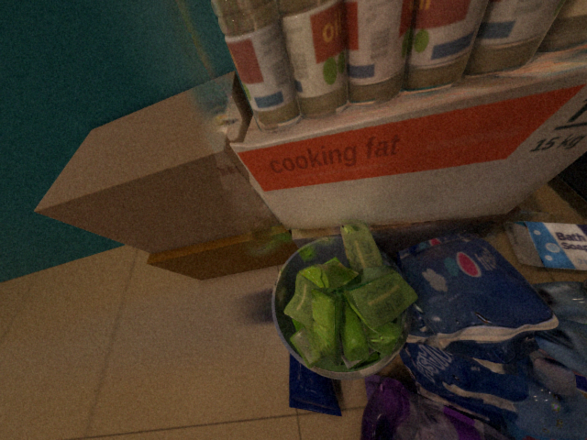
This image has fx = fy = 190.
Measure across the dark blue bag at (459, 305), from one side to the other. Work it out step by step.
Actual size ~ 13.2 cm
Edge pixels: (428, 325), (517, 270)
Apparent size = sqrt((517 - 428)**2 + (325 - 270)**2) = 105 px
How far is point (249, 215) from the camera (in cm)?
35.2
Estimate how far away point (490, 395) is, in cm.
26.2
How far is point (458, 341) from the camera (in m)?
0.223
